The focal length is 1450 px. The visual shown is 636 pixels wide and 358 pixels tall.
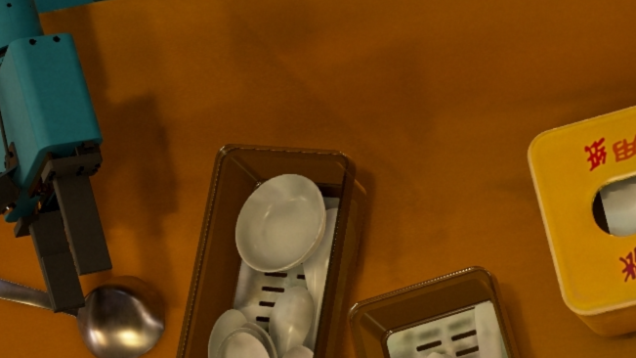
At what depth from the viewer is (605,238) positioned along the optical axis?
95.1cm

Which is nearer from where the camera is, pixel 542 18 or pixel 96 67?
pixel 542 18

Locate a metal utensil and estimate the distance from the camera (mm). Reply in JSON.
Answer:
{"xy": [138, 324], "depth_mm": 1123}

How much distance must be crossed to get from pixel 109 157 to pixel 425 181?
272 millimetres

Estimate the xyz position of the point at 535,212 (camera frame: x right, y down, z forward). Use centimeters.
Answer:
(16.0, 2.5, 107.3)

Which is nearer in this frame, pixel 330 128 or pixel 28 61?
pixel 28 61

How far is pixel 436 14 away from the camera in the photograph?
3.773 feet

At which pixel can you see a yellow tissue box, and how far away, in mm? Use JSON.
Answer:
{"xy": [630, 314], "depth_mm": 957}

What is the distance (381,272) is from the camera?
109.5 cm

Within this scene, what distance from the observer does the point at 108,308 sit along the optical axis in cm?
112.3

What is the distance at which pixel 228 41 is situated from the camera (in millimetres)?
1201

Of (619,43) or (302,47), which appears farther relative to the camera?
(302,47)

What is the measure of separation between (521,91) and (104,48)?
14.38 inches

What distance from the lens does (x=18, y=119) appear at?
1008 millimetres

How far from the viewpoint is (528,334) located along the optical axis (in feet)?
3.433

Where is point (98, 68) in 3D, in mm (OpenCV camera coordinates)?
(-188, -94, 1232)

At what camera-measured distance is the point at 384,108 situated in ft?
3.732

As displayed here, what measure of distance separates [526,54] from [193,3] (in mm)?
291

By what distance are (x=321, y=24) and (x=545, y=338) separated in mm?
318
